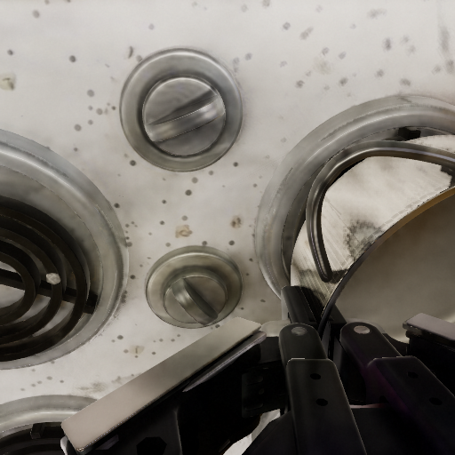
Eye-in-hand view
how far to the hob knob at (187, 128) from the fingertips
No need to be exact. Reply in plain English.
Answer: I'd put it at 9 centimetres.
